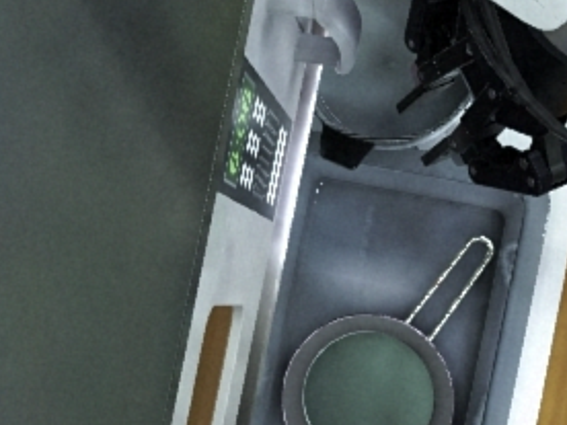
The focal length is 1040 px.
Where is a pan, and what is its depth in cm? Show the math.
Position in the image: (374, 389)
Edge pixels: (310, 333), (447, 368)
Apparent span = sqrt((447 - 310)**2 + (368 - 333)**2) = 141 px
Real span ~ 10.1 cm
Depth = focal length * real span / apparent span = 1040 * 10.1 / 141 = 74.5 cm
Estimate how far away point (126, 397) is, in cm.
33.8
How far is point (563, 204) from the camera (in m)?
0.681
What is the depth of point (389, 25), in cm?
70.0
